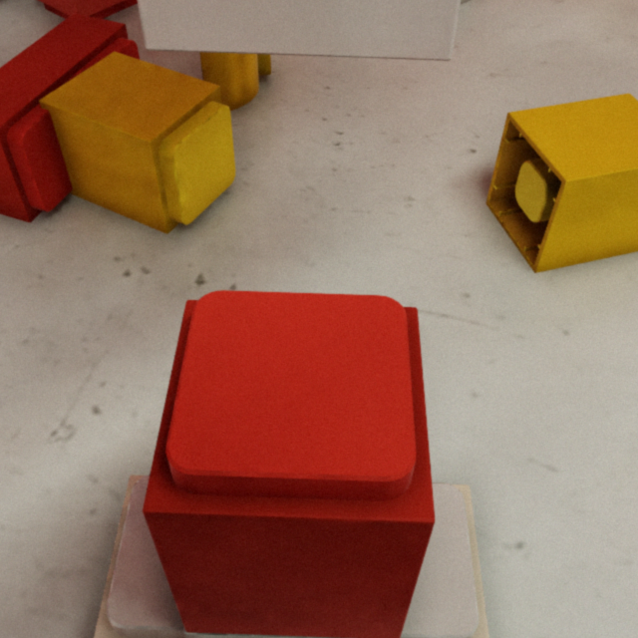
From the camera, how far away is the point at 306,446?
0.254 ft

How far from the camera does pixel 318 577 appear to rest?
3.50 inches

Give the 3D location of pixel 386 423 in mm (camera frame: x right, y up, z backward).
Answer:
(7, -12, -80)

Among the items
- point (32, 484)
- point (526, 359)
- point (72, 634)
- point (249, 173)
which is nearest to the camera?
point (72, 634)

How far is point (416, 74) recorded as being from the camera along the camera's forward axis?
27.0 cm

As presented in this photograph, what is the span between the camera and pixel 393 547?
82 millimetres

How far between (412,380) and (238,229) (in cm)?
13.0

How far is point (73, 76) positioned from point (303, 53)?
158 millimetres

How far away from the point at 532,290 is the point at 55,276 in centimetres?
13.0

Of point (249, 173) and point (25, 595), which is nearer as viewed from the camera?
point (25, 595)

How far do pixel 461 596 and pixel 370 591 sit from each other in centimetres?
3.0

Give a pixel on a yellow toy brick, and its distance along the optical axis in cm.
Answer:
(131,144), 18.8 cm

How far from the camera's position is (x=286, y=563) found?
0.086 meters

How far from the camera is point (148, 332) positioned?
7.19 inches

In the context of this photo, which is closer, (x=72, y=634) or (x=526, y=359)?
(x=72, y=634)

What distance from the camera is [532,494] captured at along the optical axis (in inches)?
6.05

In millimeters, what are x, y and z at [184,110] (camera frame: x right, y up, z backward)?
(-36, 56, -194)

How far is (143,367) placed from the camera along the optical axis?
17.5 cm
